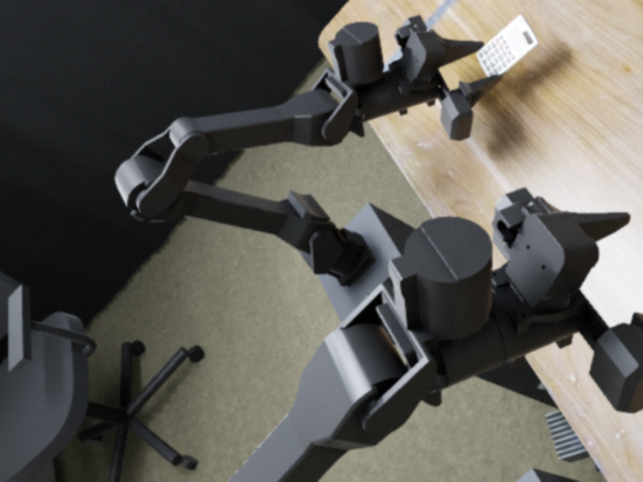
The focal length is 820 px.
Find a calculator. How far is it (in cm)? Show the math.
Pixel: (517, 29)
Edge pixels: (483, 69), (531, 28)
Apparent size = sqrt((531 - 483)**2 + (69 - 28)**2) = 63 px
Actual size ~ 8.6 cm
Distance = focal length * actual size / apparent size = 820 * 8.6 / 63 = 111.9 cm
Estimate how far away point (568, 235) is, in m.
0.56
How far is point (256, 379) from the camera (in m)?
2.61
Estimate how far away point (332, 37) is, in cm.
152.0
